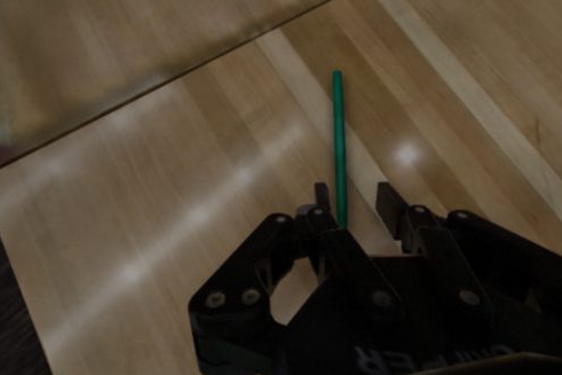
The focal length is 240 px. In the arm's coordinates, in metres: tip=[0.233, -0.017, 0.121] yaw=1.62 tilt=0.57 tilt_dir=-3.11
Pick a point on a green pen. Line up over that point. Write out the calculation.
Green pen: pixel (338, 101)
Spot straight below the gripper: (343, 197)
Gap right in the image ≈ 0.000 m
Gap up in the image ≈ 0.084 m
Image right, in the arm's axes = (cos(yaw), sin(yaw)) = (cos(1.62), sin(1.62)) = (-0.049, 0.999)
Image up, in the arm's axes = (-sin(yaw), cos(yaw)) = (-0.999, -0.049)
Move = gap right × image right + gap up × image up = 0.000 × (-0.049, 0.999) + 0.084 × (-0.999, -0.049) = (-0.084, -0.004) m
Target = tip + move = (0.233, -0.017) + (-0.084, -0.004) = (0.149, -0.021) m
Length of the move = √((-0.084)² + (-0.004)²) = 0.084 m
Already lined up (within 0.02 m)? 0.084 ≥ 0.02, so no
